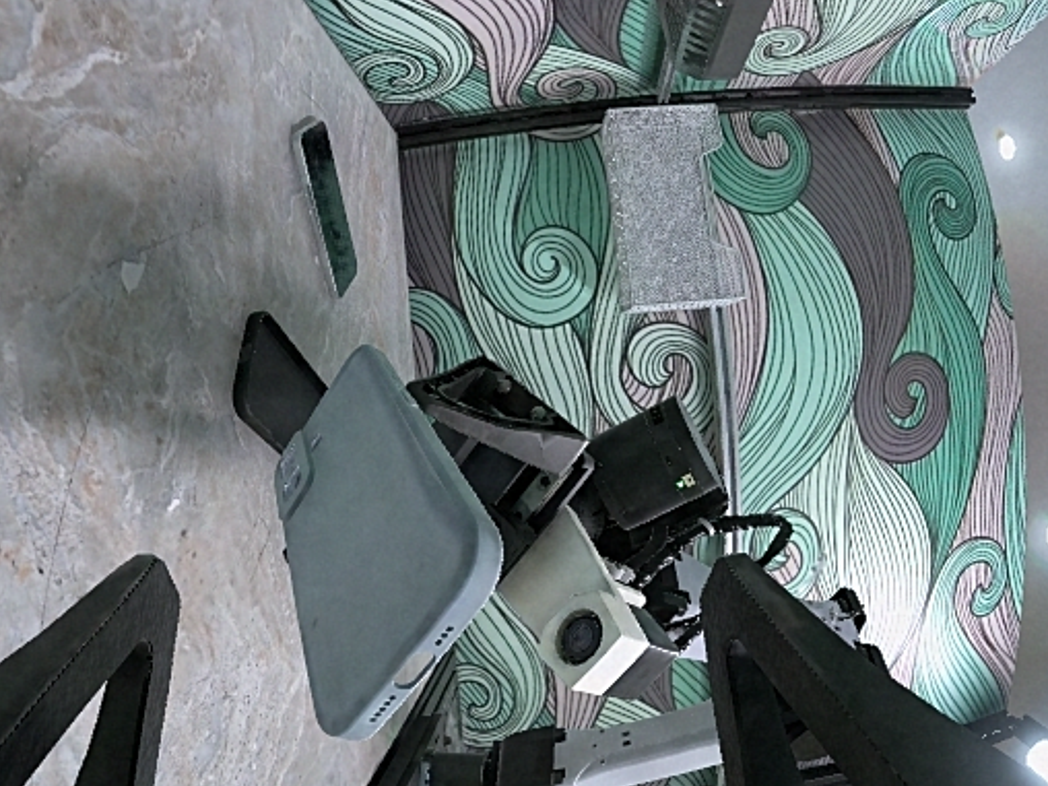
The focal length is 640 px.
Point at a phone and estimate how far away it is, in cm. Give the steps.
Position in the image: (314, 145)
Edges: (307, 125), (344, 292)
Span in pixels = sqrt((344 - 307)**2 + (292 - 125)**2) = 171 px
Actual span ~ 14.6 cm
Distance from the camera = focal length * actual span / span in pixels = 640 * 14.6 / 171 = 54.6 cm
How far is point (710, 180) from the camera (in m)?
0.800
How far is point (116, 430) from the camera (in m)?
0.253
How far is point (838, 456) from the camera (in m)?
0.768
